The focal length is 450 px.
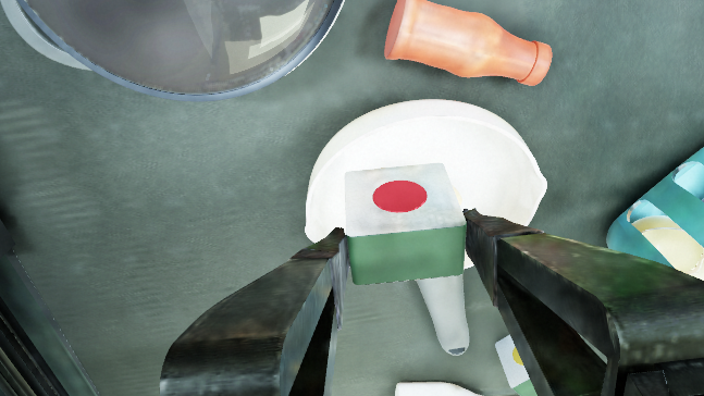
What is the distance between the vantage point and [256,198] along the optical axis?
0.264 m

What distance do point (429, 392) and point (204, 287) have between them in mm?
179

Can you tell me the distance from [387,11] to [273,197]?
0.121 m

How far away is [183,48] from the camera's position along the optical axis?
0.149 metres

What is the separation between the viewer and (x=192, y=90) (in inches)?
6.35

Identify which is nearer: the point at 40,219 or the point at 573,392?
the point at 573,392

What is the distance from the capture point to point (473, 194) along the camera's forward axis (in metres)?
0.256

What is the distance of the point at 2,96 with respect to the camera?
23.0cm

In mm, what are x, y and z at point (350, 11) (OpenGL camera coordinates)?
(0, 90, -211)

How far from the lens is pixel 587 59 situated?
0.224 meters

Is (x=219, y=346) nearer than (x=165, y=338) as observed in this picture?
Yes

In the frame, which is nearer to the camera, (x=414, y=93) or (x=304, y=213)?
(x=414, y=93)

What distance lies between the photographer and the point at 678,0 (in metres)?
0.210

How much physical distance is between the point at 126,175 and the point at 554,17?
24.2 cm

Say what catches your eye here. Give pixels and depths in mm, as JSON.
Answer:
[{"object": "green white block", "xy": [428, 230], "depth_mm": 135}, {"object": "red toy", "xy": [412, 20], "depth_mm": 186}]

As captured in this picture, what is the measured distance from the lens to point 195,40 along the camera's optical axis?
14.7 centimetres

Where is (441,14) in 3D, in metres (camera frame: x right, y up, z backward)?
(0.039, 0.080, -0.190)

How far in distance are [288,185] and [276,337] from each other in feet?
0.613
